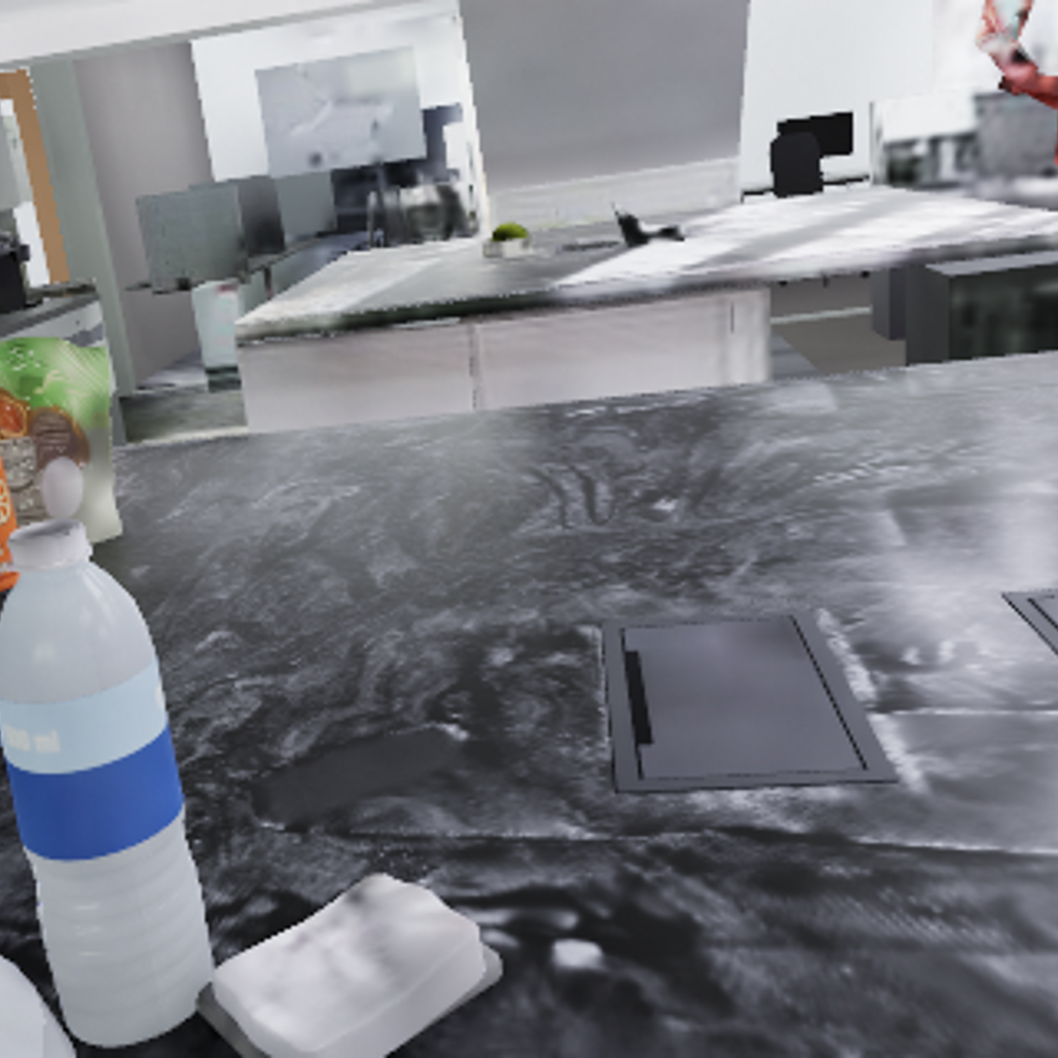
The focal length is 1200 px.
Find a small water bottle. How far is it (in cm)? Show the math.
Pixel: (130, 834)
Endpoints: (53, 570), (146, 1037)
Span in the image = √((146 - 53)² + (1037 - 570)²) = 476 px
True span ≈ 19.0 cm
Depth = focal length × true span / span in the image = 1200 × 19.0 / 476 = 47.9 cm
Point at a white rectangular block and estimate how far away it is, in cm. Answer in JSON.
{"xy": [362, 967], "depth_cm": 46.6}
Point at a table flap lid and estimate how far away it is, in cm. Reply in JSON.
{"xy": [709, 672], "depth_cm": 71.7}
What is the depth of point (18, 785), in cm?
45.1
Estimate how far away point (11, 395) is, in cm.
114.6
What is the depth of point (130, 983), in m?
0.466
